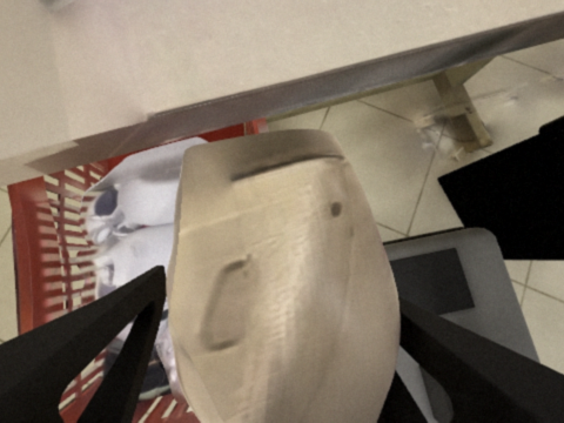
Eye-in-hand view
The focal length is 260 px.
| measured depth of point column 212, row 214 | 6.5 cm. |
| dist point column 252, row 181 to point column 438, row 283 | 76.6 cm. |
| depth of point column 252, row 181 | 6.7 cm. |
